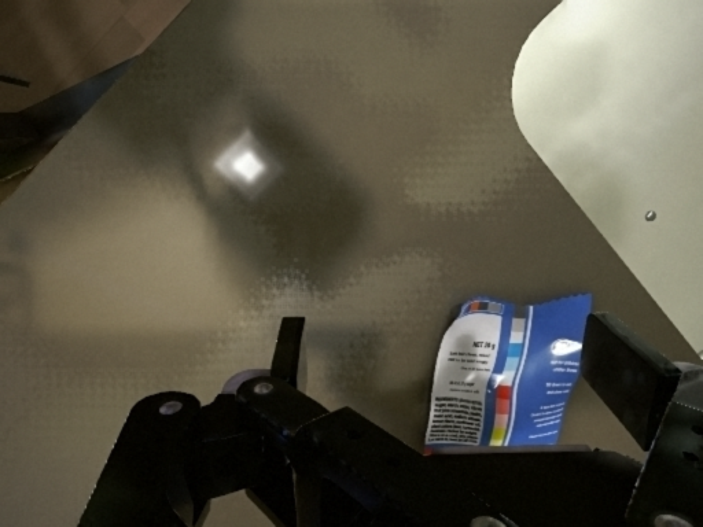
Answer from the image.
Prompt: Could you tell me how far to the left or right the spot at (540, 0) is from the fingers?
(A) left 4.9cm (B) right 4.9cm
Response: B

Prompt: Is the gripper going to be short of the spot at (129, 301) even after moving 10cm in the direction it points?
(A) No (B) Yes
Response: A

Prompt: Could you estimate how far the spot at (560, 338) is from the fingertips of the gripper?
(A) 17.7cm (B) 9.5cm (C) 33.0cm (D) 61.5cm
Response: B

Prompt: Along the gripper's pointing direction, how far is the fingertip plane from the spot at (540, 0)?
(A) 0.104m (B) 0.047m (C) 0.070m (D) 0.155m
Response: C

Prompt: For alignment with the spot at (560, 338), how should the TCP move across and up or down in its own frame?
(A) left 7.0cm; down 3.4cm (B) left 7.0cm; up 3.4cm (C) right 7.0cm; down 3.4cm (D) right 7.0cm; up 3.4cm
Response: C

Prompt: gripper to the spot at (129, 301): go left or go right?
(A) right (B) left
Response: B

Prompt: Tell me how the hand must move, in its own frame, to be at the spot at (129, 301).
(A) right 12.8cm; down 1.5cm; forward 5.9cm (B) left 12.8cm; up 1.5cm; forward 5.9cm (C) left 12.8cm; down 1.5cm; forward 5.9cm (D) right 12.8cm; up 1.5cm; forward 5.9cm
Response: C

